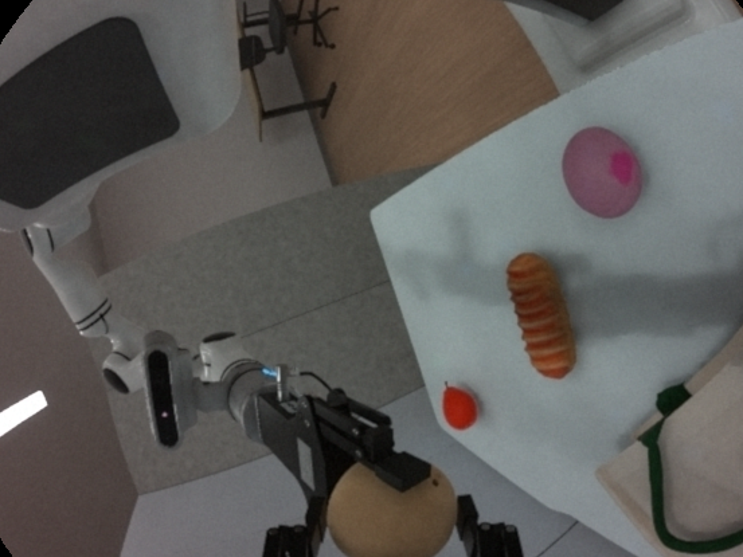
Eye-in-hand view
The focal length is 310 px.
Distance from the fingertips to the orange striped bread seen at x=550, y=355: 243 mm.
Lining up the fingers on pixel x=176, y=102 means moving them 132 mm left and 220 mm up.
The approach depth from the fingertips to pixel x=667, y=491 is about 24 mm.
